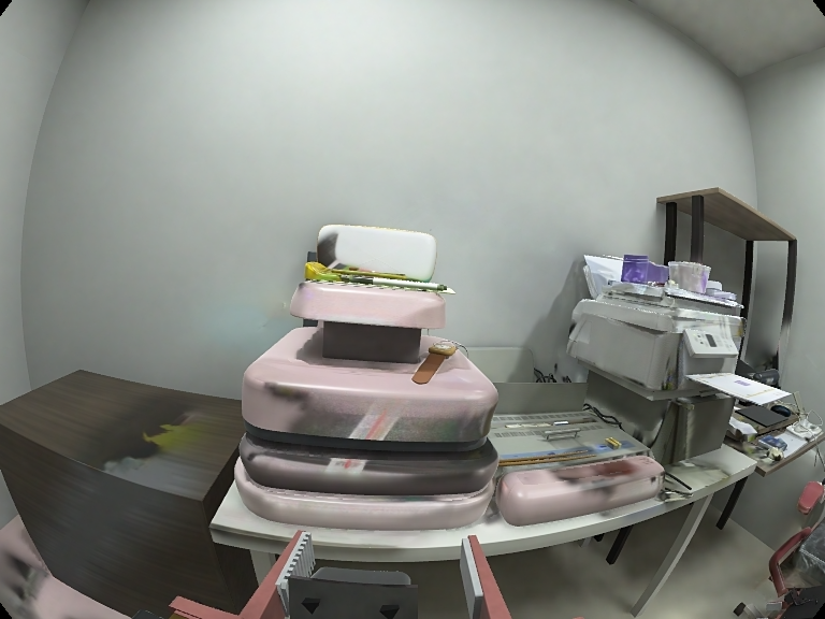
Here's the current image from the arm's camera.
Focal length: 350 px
Right now, the large pink machine at <391, 463> is 305 millimeters from the gripper tips.
To face the white pen at <377, 281> head-on, the hand should translate 38 millimeters left and 168 millimeters up.
Relative to the end effector, the point at <554, 532> falls on the right.
In gripper coordinates, the offset from the fingertips to the point at <417, 288> is 19 millimeters right, 157 millimeters up and 362 millimeters forward.
The point at <548, 527> lies roughly 435 millimeters from the fingertips.
Along the gripper's pointing direction, the white pen at <377, 281> lies ahead of the fingertips by 359 millimeters.
The camera is separated from the point at <554, 532> by 423 millimeters.
